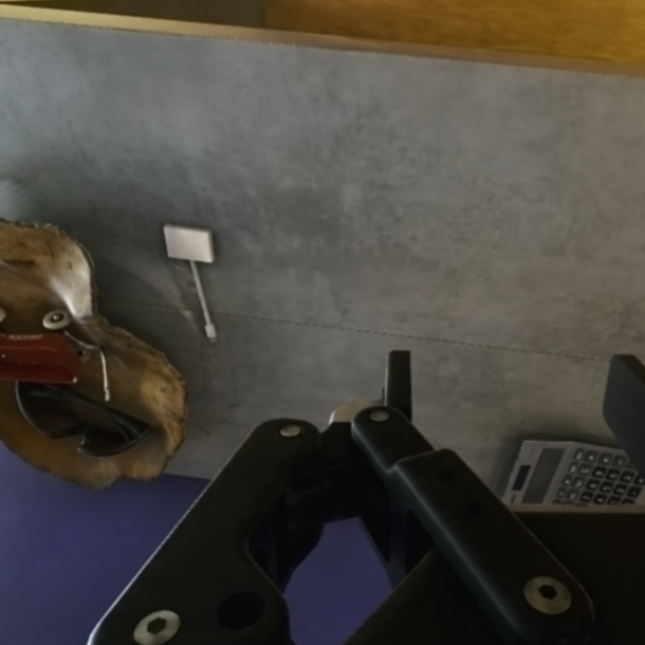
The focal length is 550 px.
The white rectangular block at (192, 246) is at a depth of 484 mm.
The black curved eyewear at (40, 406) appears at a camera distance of 593 mm.
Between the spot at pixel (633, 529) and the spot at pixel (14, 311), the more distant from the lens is the spot at pixel (14, 311).
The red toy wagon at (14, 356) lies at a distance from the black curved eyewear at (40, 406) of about 61 mm.
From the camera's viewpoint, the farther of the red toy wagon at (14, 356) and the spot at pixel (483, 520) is the red toy wagon at (14, 356).
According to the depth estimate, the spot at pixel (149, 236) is 498 mm from the camera.
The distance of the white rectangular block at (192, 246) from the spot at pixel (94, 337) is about 131 mm.
